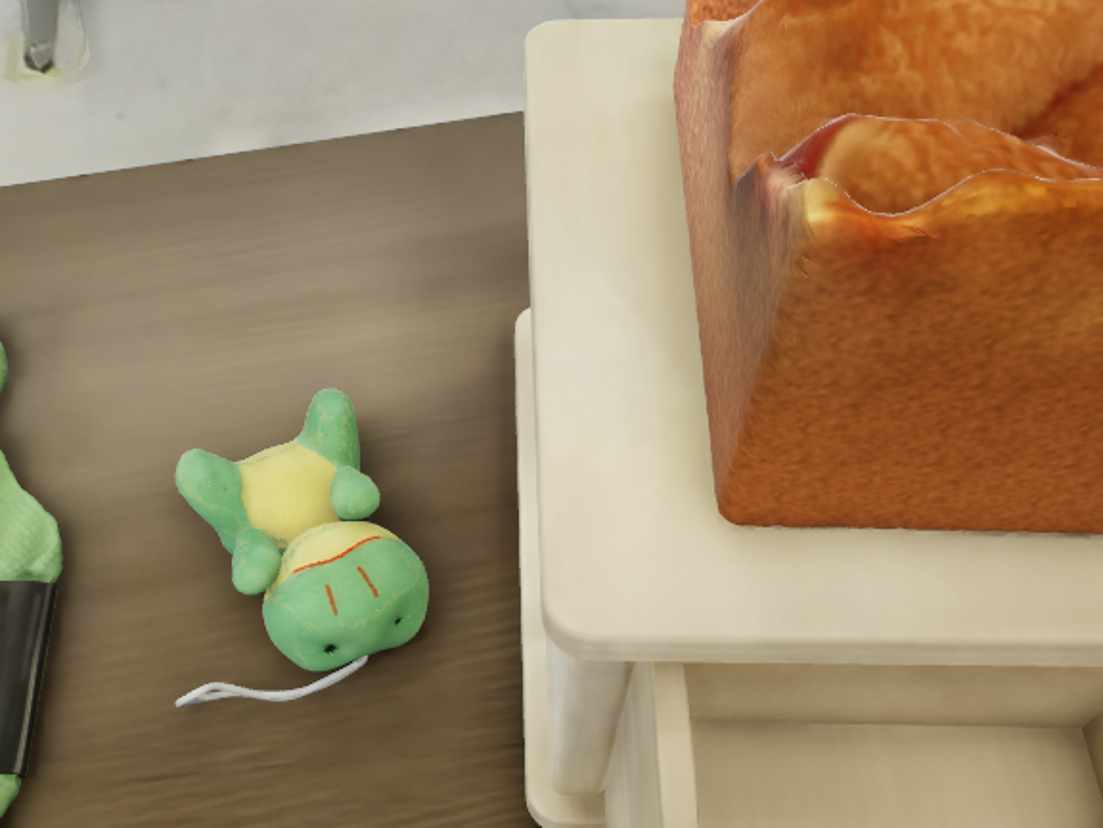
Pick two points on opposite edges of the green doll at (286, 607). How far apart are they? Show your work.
Physical size ≈ 6.2 cm
Endpoints: (221, 458), (322, 688)
Size in pixels = sqrt((322 - 221)^2 + (688 - 458)^2) = 251 px
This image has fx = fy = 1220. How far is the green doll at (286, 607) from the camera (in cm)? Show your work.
Distance = focal length * physical size / size in pixels = 1220 * 6.2 / 251 = 30.1 cm
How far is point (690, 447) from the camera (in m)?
0.208
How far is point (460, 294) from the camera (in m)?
0.374
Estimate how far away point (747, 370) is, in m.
0.174
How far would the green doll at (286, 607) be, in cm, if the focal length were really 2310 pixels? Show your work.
Distance = focal length * physical size / size in pixels = 2310 * 6.2 / 251 = 57.1 cm
